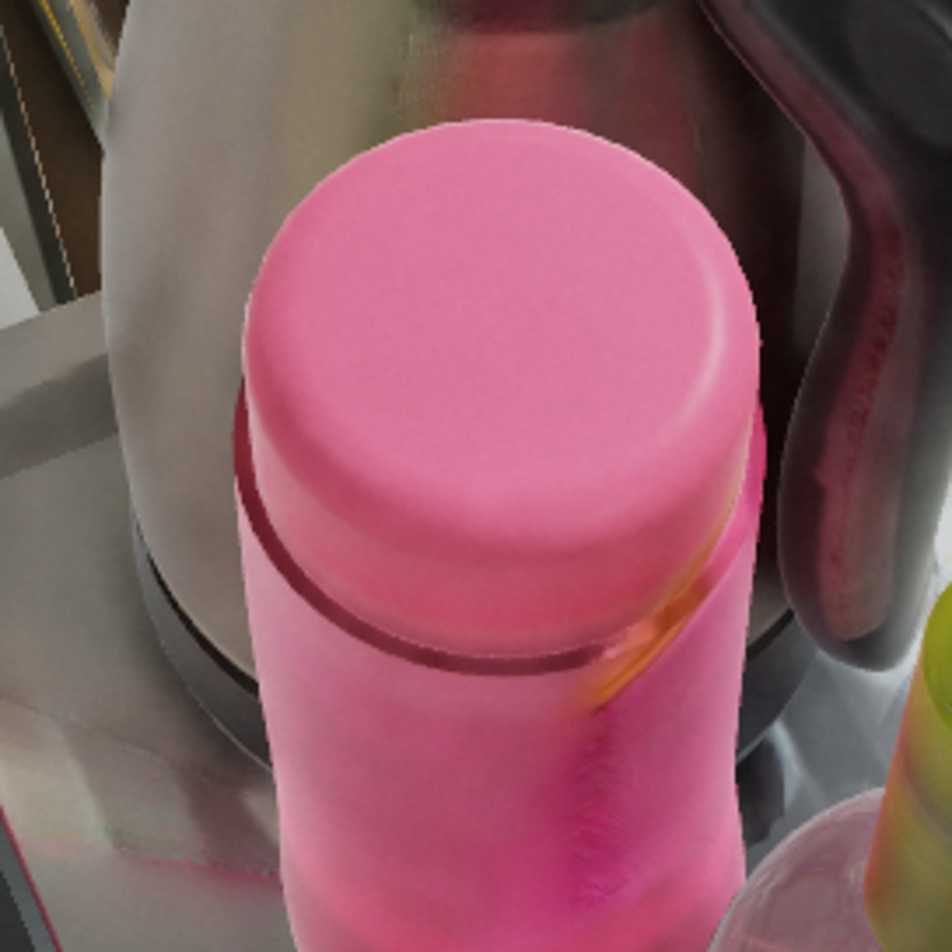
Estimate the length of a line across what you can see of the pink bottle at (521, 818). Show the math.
Real span: about 7.5 cm
Edges: (280, 810), (741, 826)
Span in the image = sqrt((741 - 280)^2 + (826 - 810)^2) = 461 px
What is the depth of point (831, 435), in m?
0.598
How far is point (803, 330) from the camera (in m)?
0.610
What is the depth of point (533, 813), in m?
0.489
